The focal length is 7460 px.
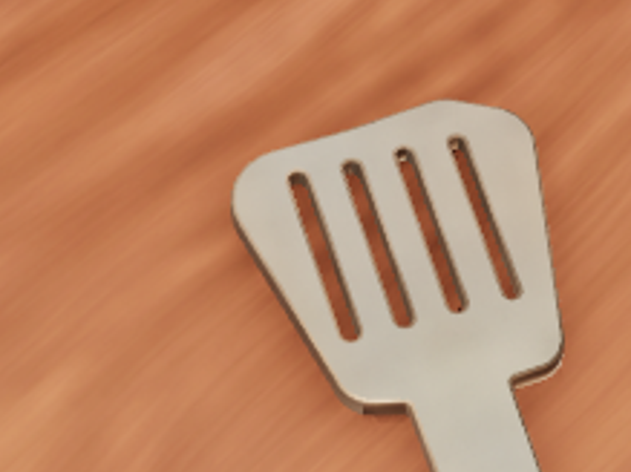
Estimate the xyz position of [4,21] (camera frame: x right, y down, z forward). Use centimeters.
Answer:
(-3.9, -2.7, 94.2)

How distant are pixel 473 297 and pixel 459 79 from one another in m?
0.034

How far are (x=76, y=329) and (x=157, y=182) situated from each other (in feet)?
0.077

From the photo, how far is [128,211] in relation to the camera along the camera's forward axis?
36.55 inches

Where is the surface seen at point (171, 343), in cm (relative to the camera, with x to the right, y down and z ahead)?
(-1.8, 1.3, 91.9)

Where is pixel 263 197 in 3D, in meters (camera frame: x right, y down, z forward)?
(-0.006, -0.005, 0.926)

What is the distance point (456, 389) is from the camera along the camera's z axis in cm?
91.2

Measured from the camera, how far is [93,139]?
3.063 ft

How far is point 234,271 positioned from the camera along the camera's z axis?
92.4 centimetres

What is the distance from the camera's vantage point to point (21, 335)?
3.016 feet

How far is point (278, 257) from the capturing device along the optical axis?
92.1cm

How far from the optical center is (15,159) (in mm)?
932

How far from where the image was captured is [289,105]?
3.074 feet

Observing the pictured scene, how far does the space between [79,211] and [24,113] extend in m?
0.016

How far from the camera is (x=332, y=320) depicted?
91.7 cm
